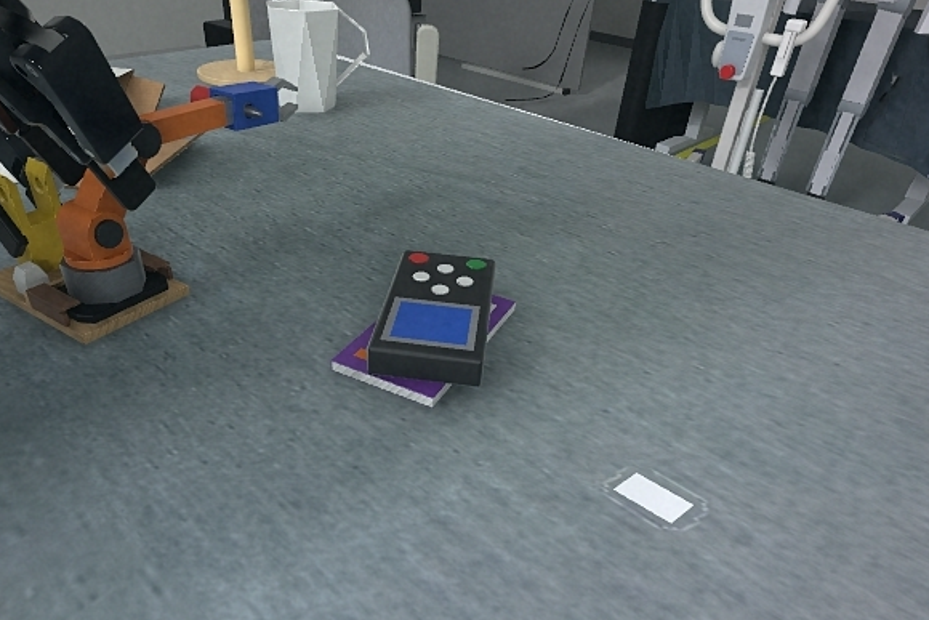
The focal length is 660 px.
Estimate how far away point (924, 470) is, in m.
0.318
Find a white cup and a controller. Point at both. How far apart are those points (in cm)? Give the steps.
White cup: at (313, 55), depth ~ 69.2 cm
Controller: at (431, 322), depth ~ 35.2 cm
Gap across the image ~ 33.1 cm
Depth gap = 69.2 - 35.2 = 34.0 cm
Total distance = sqrt(gap across the image**2 + depth gap**2) = sqrt(33.1**2 + 34.0**2) = 47.5 cm
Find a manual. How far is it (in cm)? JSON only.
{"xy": [417, 390], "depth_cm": 33.6}
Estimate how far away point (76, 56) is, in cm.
26.2
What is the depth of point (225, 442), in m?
0.309
